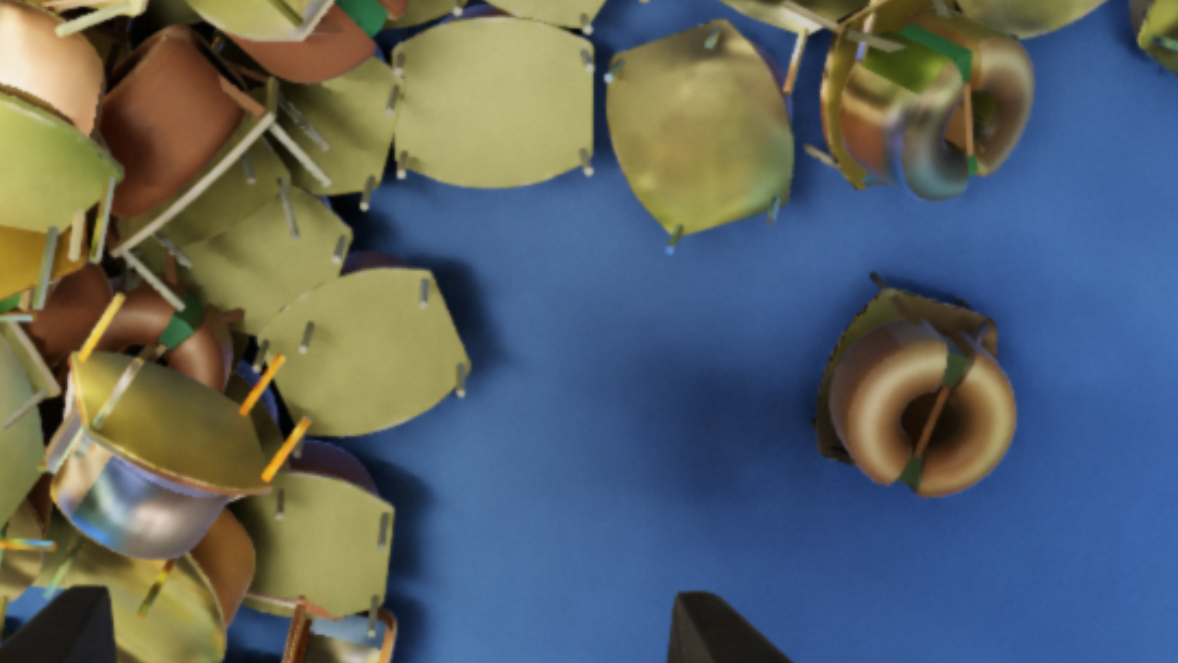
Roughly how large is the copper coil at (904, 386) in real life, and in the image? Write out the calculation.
True size ≈ 3.0 cm
Edge pixels: (827, 363), (1016, 420)
Size in pixels = √((1016 − 827)² + (420 − 363)²) = 197 px
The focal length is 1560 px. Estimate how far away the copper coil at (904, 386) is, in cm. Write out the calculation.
Distance = focal length × true size / size in pixels = 1560 × 3.0 / 197 = 23.8 cm
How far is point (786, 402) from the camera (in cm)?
27.2
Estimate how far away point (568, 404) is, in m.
0.27
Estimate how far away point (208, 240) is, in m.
0.25
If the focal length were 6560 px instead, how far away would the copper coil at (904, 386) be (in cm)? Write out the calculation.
Distance = focal length × true size / size in pixels = 6560 × 3.0 / 197 = 99.9 cm
